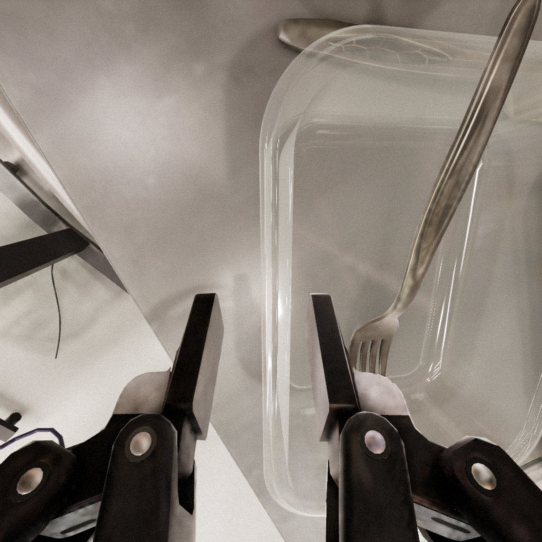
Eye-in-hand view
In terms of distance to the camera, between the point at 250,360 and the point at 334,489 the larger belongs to the point at 250,360.
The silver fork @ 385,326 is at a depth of 0.148 m.
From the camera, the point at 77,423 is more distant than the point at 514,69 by 1.028 m.
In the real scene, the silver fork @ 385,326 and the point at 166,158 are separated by 0.135 m, point to point.
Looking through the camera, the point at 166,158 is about 0.122 m away.
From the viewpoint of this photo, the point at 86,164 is 0.118 m away.
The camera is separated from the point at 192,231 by 0.132 m.
